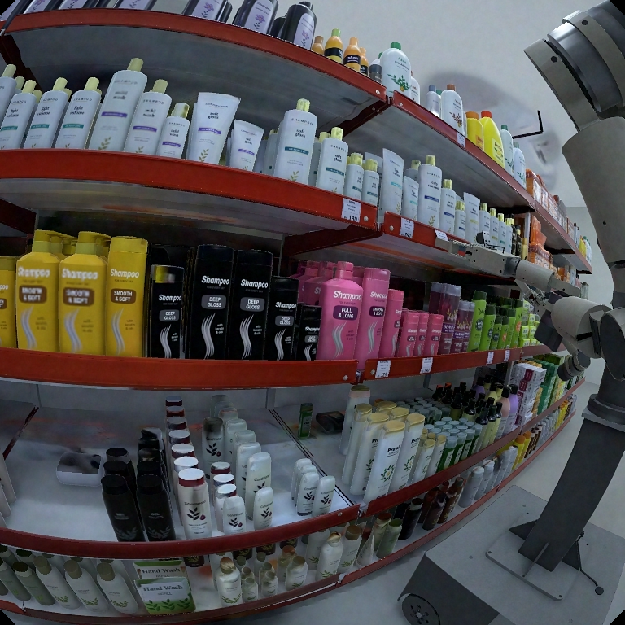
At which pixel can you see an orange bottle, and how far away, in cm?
(356,57), 49.2 cm

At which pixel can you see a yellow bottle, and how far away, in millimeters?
[45, 260], 312 millimeters

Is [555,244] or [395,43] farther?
[555,244]

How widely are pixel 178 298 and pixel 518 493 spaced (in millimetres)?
1112

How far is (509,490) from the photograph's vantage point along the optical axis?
710mm

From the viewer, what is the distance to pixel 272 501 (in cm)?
47.3

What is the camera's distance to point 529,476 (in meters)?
1.172

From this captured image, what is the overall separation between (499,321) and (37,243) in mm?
1221

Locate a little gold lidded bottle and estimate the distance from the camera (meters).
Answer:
(427, 456), 0.644 meters

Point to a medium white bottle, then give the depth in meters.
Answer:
(334, 171), 0.524 meters

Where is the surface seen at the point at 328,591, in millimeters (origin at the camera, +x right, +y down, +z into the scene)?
(48, 839, 614)

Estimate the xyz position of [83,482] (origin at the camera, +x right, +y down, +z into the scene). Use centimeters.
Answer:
(-50.3, 37.3, 43.9)

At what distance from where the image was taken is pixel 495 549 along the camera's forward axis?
1.527 ft

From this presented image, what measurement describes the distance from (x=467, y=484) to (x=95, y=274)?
4.214 ft

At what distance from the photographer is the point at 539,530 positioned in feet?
1.350

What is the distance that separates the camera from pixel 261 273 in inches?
18.99

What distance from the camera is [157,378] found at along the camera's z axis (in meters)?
0.419

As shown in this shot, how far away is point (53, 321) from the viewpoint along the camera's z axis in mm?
335

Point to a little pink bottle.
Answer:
(433, 324)

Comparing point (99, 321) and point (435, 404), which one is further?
point (435, 404)

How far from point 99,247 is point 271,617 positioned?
0.984 metres

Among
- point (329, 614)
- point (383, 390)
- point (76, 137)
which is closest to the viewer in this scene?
point (76, 137)
